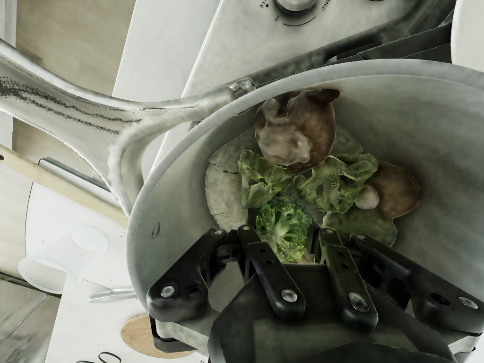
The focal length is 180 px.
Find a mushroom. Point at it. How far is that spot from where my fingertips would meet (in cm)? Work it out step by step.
Where the fingertips would meet: at (275, 216), depth ≈ 17.0 cm
Mushroom: at (301, 136), depth ≈ 11.8 cm
Ahead = object depth − fingertip depth = 11.8 − 17.0 = -5.2 cm
Right of the fingertips ≈ 0.7 cm
Down from the fingertips ≈ -6.3 cm
Straight-line distance = √(ahead² + right² + down²) = √((-5.2)² + 0.7² + (-6.3)²) = 8.2 cm
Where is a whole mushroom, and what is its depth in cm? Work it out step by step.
Location: (377, 191)
Edges: (382, 213), (399, 166)
Apparent span = √((399 − 382)² + (213 − 166)²) = 50 px
True span ≈ 3.9 cm
Depth = focal length × true span ÷ apparent span = 180 × 3.9 ÷ 50 = 14.0 cm
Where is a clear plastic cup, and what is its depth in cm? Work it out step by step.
Location: (62, 271)
Edges: (52, 240), (79, 282)
Apparent span = √((79 − 52)² + (282 − 240)²) = 50 px
True span ≈ 6.6 cm
Depth = focal length × true span ÷ apparent span = 180 × 6.6 ÷ 50 = 23.8 cm
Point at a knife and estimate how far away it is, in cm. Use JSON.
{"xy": [120, 292], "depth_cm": 32.7}
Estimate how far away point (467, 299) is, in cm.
7.3
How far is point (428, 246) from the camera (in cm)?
13.2
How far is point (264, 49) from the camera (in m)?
0.17
